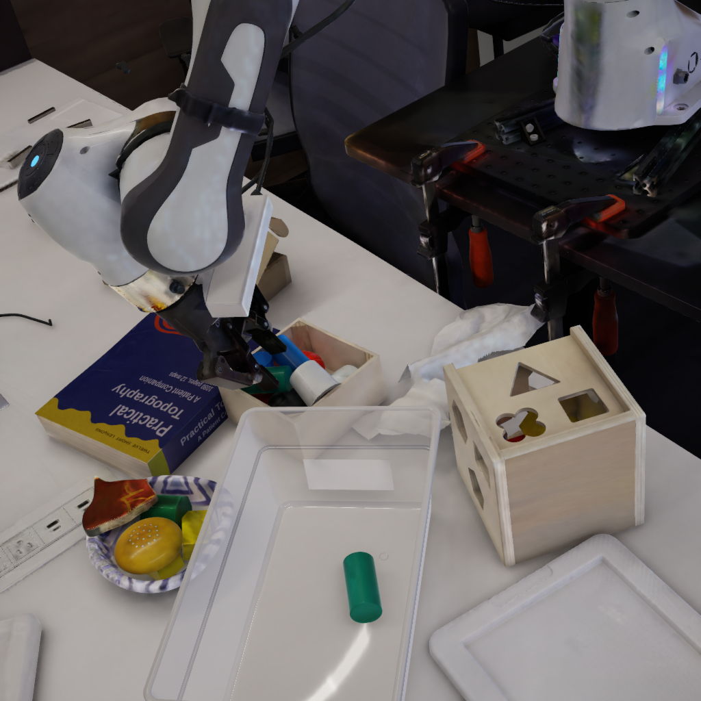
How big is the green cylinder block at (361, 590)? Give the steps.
Actual size ≈ 6.5 cm
Edge pixels: (356, 552), (367, 622)
Size in the image = √((367 - 356)² + (622 - 552)²) = 71 px
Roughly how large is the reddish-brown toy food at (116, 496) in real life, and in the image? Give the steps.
Actual size ≈ 6.8 cm
Edge pixels: (85, 510), (149, 483)
Size in the image = √((149 - 85)² + (510 - 483)²) = 69 px
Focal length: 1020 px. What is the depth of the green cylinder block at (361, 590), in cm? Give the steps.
Distance from the camera = focal length · actual size / size in the image = 1020 · 6.5 / 71 = 93.4 cm
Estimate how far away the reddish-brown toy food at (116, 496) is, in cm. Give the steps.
Distance from the camera = focal length · actual size / size in the image = 1020 · 6.8 / 69 = 100.5 cm
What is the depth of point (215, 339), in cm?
102.5
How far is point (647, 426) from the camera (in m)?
1.06
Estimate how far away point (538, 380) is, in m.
1.15
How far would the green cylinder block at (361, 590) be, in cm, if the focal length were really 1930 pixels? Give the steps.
Distance from the camera = focal length · actual size / size in the image = 1930 · 6.5 / 71 = 176.7 cm
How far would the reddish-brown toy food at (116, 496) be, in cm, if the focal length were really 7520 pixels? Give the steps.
Distance from the camera = focal length · actual size / size in the image = 7520 · 6.8 / 69 = 741.1 cm
